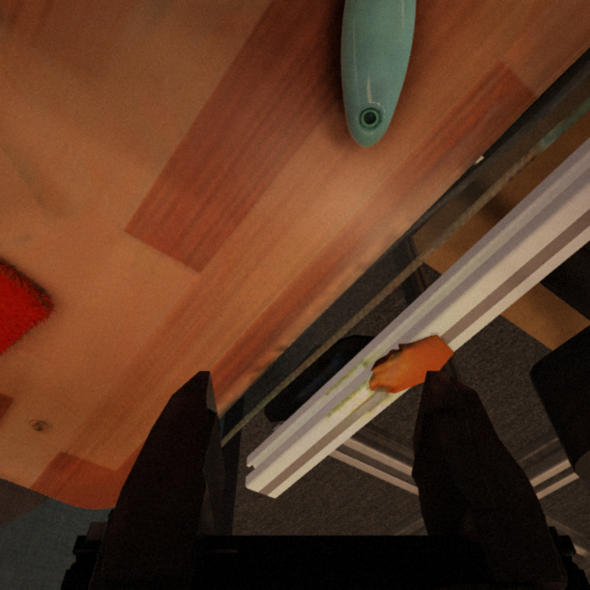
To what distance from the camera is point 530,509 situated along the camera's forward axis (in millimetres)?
101

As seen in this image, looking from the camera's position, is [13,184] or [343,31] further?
[13,184]

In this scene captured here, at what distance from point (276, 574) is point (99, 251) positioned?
129 millimetres

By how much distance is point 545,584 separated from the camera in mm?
91

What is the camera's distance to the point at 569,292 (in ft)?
2.001

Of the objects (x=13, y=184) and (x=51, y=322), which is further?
(x=51, y=322)

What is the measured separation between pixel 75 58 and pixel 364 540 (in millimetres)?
142

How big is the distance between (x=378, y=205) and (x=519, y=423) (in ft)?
3.397

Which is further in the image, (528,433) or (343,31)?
(528,433)

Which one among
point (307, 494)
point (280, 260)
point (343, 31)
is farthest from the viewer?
point (307, 494)

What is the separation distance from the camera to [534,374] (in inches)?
8.89

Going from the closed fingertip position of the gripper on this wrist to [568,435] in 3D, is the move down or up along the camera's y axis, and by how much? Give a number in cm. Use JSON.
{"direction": "down", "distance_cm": 2.3}

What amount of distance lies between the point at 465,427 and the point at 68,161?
0.138m

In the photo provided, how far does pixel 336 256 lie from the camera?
193mm

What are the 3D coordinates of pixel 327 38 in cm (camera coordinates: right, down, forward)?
(0.9, -7.0, 14.8)

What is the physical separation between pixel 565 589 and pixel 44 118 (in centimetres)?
17.3

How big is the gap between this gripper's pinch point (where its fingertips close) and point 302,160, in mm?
77

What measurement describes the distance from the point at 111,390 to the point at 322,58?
0.161m

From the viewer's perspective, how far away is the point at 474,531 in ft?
0.324

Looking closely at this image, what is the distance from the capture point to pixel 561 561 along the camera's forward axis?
0.095 metres

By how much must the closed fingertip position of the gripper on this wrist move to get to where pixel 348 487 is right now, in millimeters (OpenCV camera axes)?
(114, 402, 1074)

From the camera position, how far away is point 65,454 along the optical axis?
0.262m

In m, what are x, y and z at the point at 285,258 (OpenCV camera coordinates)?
(-0.003, -0.013, 0.193)

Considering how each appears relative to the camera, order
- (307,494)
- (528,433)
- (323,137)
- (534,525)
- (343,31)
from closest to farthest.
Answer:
(534,525)
(343,31)
(323,137)
(528,433)
(307,494)

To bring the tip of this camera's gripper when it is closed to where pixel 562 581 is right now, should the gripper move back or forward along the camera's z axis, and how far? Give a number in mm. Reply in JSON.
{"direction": "back", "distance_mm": 49}

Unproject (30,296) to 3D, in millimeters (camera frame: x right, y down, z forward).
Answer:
(-95, 1, 195)

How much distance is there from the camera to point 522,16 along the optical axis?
14.5 centimetres
